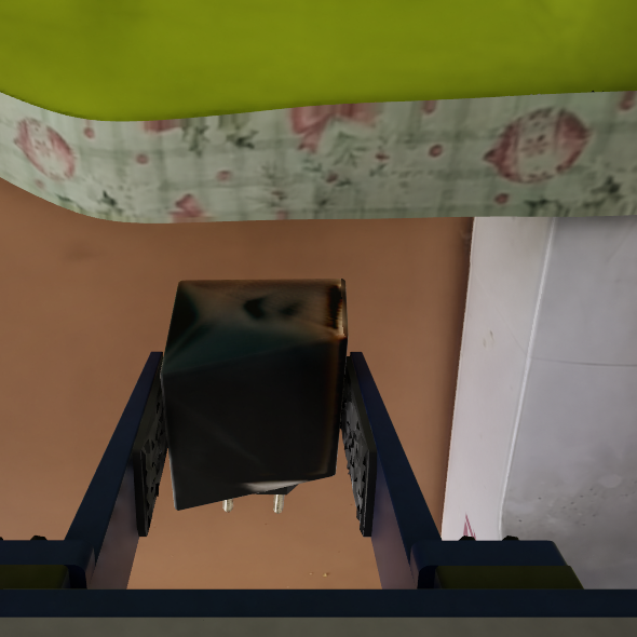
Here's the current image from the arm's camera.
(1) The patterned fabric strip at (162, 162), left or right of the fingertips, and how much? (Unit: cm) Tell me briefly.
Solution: Maybe 3.0 cm to the left.
